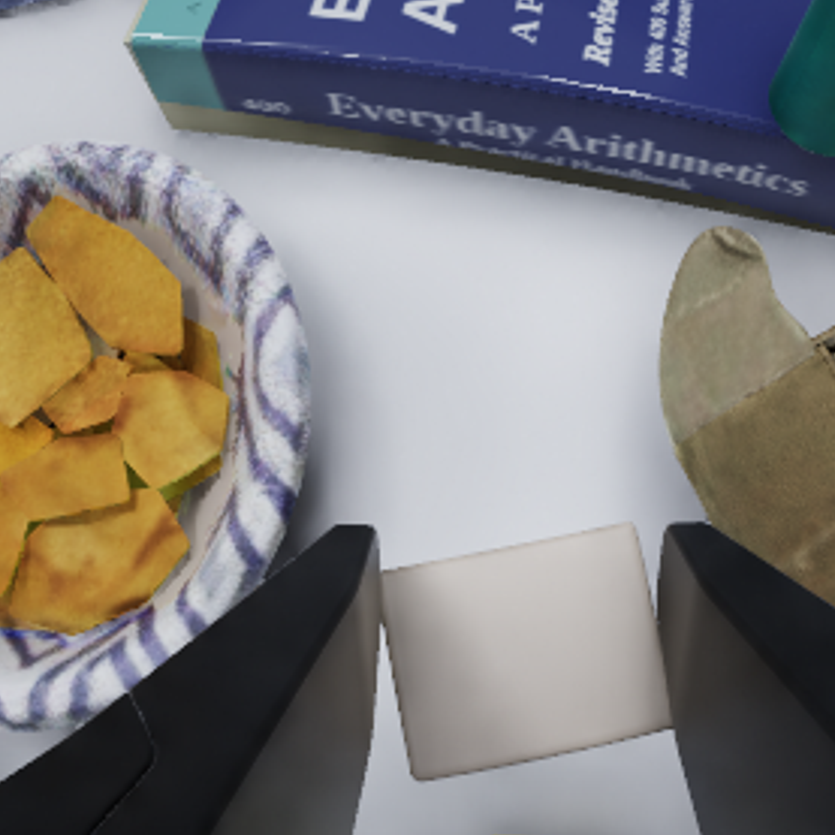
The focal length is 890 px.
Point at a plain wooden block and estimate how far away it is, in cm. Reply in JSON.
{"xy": [586, 649], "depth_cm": 8.4}
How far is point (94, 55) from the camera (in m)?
0.271
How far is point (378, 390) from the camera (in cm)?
23.3
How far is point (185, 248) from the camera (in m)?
0.219
